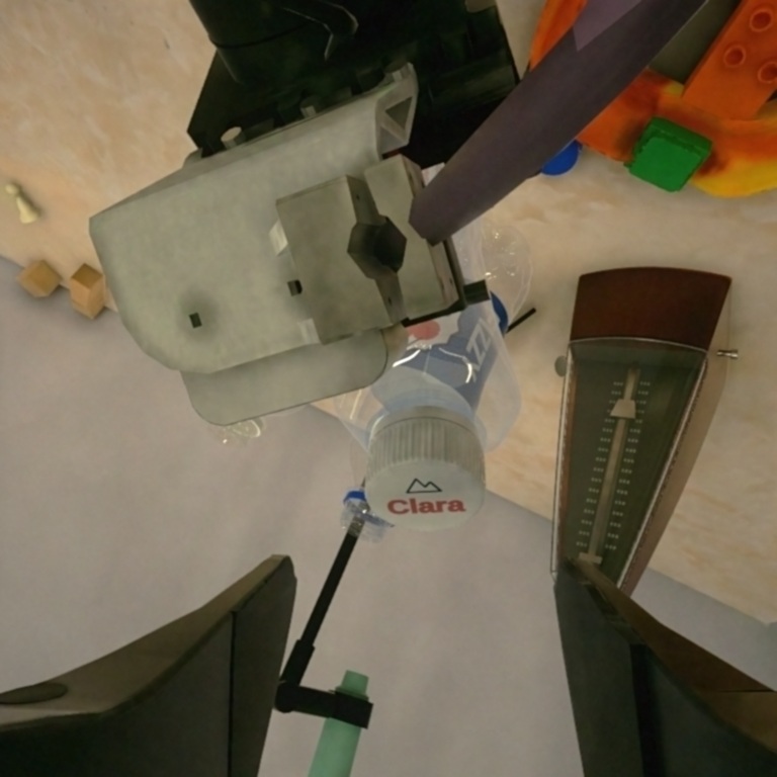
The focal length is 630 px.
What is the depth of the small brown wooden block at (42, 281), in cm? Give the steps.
Real span ≈ 4.2 cm
Endpoints: (27, 266), (52, 291)
Apparent span = √((52 - 27)² + (291 - 266)²) = 35 px
Depth = focal length × real span / apparent span = 630 × 4.2 / 35 = 75.6 cm
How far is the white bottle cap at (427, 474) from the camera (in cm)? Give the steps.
Real span ≈ 2.9 cm
Endpoints: (366, 474), (485, 474)
Apparent span = 485 - 366 = 119 px
Depth = focal length × real span / apparent span = 630 × 2.9 / 119 = 15.4 cm
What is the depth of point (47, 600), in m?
0.614
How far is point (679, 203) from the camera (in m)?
0.361
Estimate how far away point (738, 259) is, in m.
0.374
